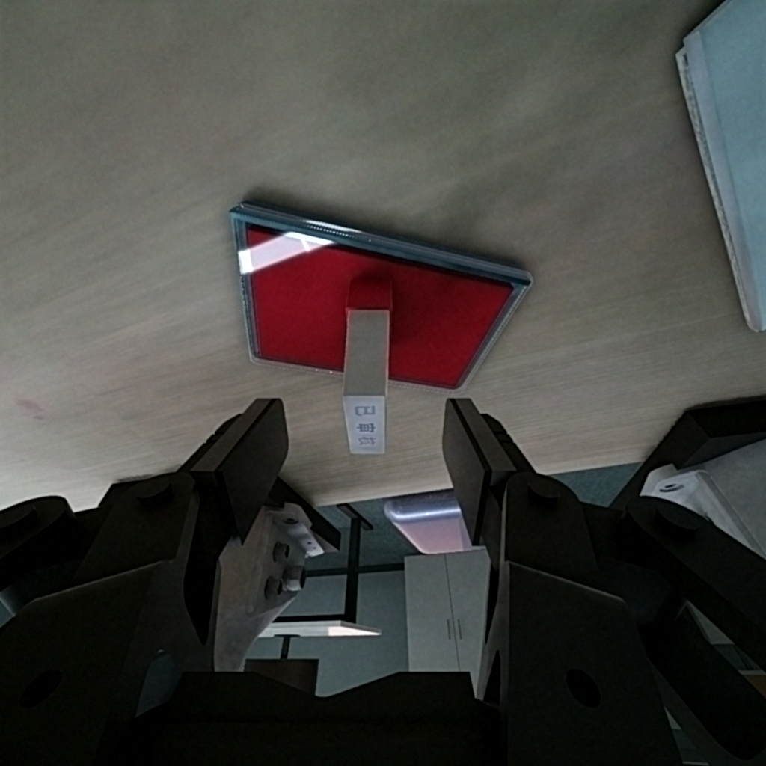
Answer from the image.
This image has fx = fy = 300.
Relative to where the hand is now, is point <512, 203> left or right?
Right.

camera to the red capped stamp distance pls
~0.102 m.

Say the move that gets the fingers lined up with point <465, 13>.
0.029 m to the right; 0.113 m up.

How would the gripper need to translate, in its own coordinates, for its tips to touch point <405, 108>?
0.014 m to the right; 0.096 m up; 0.041 m forward.

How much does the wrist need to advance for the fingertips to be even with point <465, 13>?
~0.034 m.

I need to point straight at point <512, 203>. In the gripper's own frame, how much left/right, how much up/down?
0.057 m to the right; 0.070 m up.

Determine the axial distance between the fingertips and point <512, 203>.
~0.052 m.

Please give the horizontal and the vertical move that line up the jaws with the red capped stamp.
0.001 m to the right; 0.024 m up.

